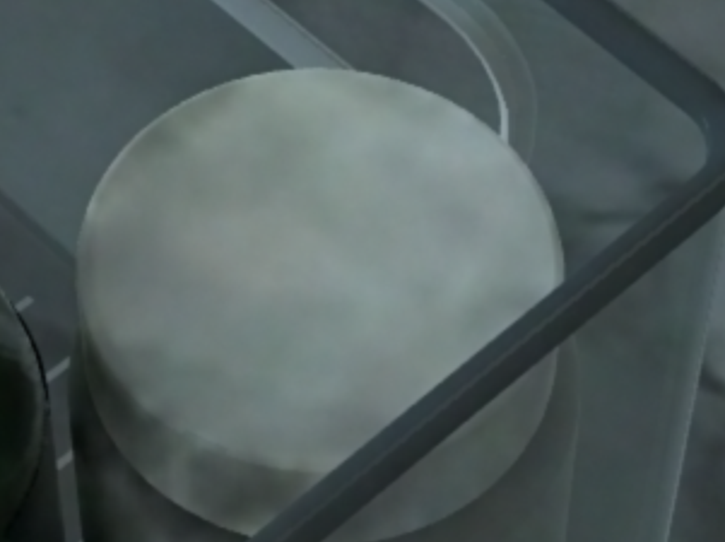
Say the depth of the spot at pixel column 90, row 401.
32.0 cm
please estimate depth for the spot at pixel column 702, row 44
45.9 cm
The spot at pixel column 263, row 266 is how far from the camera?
30.9 cm
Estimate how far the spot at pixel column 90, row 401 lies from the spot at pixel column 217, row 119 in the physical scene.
3.0 cm
